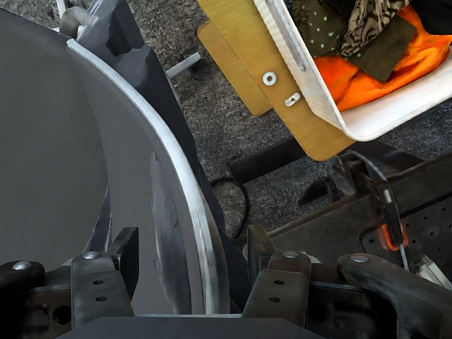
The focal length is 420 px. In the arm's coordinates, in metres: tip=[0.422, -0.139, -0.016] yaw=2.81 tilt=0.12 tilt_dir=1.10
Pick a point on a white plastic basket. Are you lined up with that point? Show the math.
White plastic basket: at (398, 103)
Where the gripper would land: (193, 240)
Gap right in the image: about 0.232 m
Gap up in the image: about 0.027 m
Image right, in the arm's axes = (cos(yaw), sin(yaw)) = (cos(2.81), sin(2.81)) = (-0.946, 0.326)
Image up, in the arm's axes = (-sin(yaw), cos(yaw)) = (-0.326, -0.946)
Move = gap right * image right + gap up * image up = 0.232 * (-0.946, 0.326) + 0.027 * (-0.326, -0.946) = (-0.228, 0.050) m
Target = tip + move = (0.422, -0.139) + (-0.228, 0.050) = (0.194, -0.089) m
Length of the move = sqrt((-0.228)^2 + 0.050^2) = 0.233 m
Lined up (within 0.02 m)? 0.233 >= 0.02, so no
